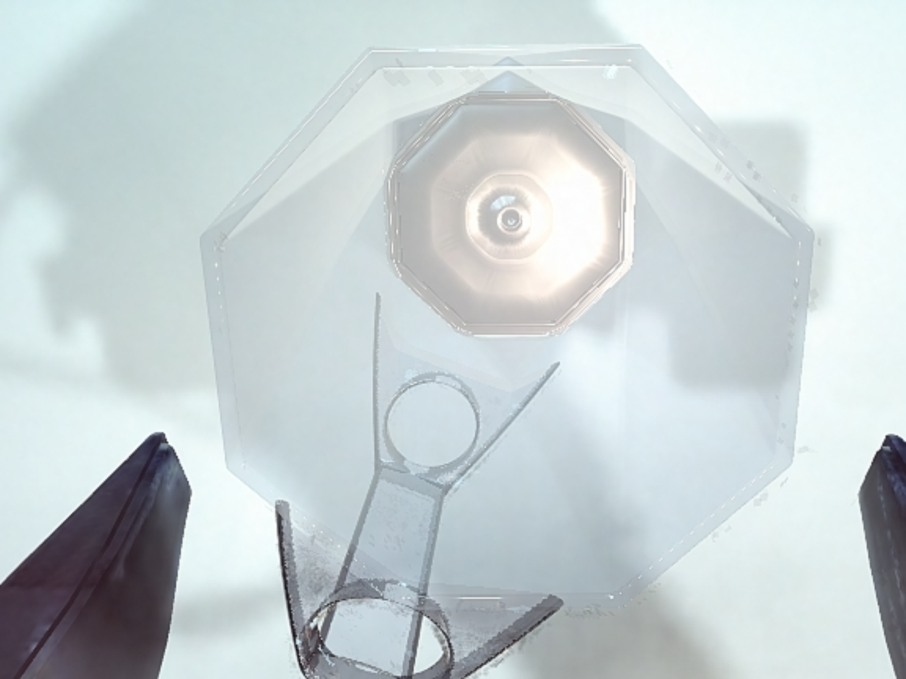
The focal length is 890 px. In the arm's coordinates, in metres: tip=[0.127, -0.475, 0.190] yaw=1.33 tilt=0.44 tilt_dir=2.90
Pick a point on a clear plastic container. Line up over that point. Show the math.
Clear plastic container: at (438, 244)
Going straight down, the gripper lands at: (518, 275)
Offset right in the image ≈ -0.019 m
Offset up in the image ≈ 0.007 m
Image right, in the arm's axes = (cos(yaw), sin(yaw)) = (cos(1.33), sin(1.33)) = (0.238, 0.971)
Image up, in the arm's axes = (-sin(yaw), cos(yaw)) = (-0.971, 0.238)
Move = offset right · image right + offset up · image up = -0.019 · (0.238, 0.971) + 0.007 · (-0.971, 0.238) = (-0.011, -0.017) m
Target = tip + move = (0.127, -0.475) + (-0.011, -0.017) = (0.116, -0.492) m
Length of the move = √((-0.011)² + (-0.017)²) = 0.02025 m
Lined up to begin with (within 0.02 m)? 0.02025 ≥ 0.02, so no
